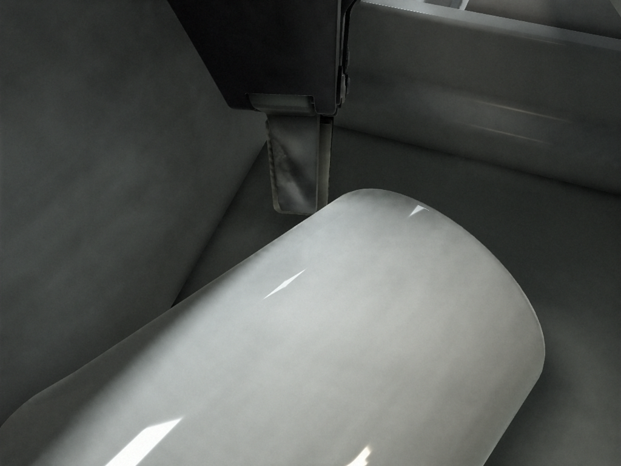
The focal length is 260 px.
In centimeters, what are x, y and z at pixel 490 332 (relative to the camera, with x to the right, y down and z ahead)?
(3.6, 2.0, 5.2)

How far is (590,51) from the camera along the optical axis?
0.438 ft

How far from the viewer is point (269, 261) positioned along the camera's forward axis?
63 mm

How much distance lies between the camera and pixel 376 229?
0.06m

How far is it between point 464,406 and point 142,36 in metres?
0.12

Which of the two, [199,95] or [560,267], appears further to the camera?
[560,267]

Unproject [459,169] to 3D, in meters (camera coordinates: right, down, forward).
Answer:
(0.105, -0.044, 0.182)

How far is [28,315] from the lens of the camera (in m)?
0.06

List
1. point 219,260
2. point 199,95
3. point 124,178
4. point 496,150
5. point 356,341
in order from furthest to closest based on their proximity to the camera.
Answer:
point 496,150 > point 219,260 > point 199,95 > point 124,178 > point 356,341

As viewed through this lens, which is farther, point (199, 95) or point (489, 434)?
point (199, 95)

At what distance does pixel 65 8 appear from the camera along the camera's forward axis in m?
0.06

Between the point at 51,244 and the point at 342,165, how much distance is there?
15.1 centimetres

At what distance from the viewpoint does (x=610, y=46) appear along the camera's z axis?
13.3 cm

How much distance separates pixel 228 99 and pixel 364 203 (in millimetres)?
41

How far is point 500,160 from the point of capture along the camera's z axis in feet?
0.60

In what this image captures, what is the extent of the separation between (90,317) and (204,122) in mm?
83

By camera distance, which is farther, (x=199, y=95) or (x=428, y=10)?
(x=428, y=10)

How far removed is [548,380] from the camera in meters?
0.12

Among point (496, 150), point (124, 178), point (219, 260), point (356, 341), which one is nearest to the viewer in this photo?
point (356, 341)

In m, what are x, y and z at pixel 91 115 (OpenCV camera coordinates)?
(-0.055, -0.030, 0.066)

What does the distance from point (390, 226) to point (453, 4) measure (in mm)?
647

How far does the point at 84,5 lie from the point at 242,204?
0.349 feet

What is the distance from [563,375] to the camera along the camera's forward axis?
0.12m
